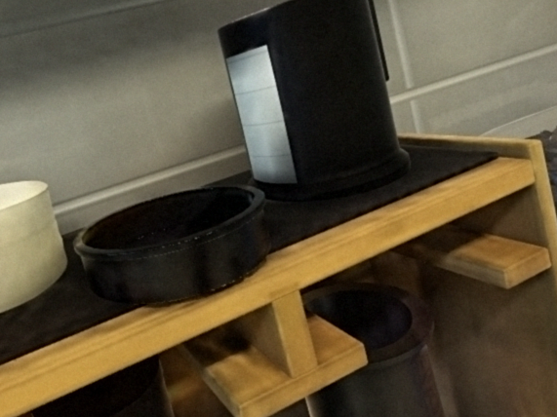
* **camera-to-shallow black round container seen at column 145, row 256 distance:** 0.143 metres
* **range to point column 555, row 388:** 0.263 metres
* **measured depth of point column 5, row 380:** 0.125 metres
* **d_depth(point column 466, row 265, point column 363, row 224):** 0.048 metres
* **point column 549, row 75 range from camera:** 0.443 metres
